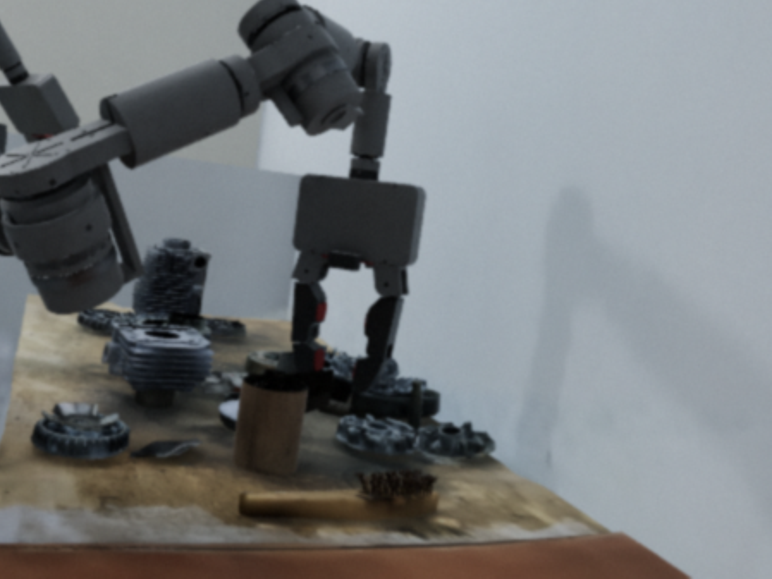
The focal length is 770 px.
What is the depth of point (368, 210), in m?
1.07
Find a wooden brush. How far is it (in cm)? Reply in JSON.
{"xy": [386, 504], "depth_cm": 77.8}
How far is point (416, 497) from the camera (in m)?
0.80
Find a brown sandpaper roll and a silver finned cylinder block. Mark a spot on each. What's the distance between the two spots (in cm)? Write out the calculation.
Brown sandpaper roll: at (265, 421), depth: about 85.6 cm
Silver finned cylinder block: at (153, 371), depth: about 102.4 cm
Difference in the image plane: about 15.5 cm
Depth difference = 102.4 - 85.6 = 16.8 cm
Distance = sqrt(difference in the image plane^2 + depth difference^2) = sqrt(15.5^2 + 16.8^2) = 22.9 cm
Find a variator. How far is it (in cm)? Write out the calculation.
Pixel: (355, 437)
Edge pixels: (337, 427), (416, 441)
Apparent size = sqrt((416 - 337)^2 + (441 - 427)^2) = 80 px
Real size: about 10.2 cm
Distance from the camera = focal length * real size / apparent size = 770 * 10.2 / 80 = 98.2 cm
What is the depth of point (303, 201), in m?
1.11
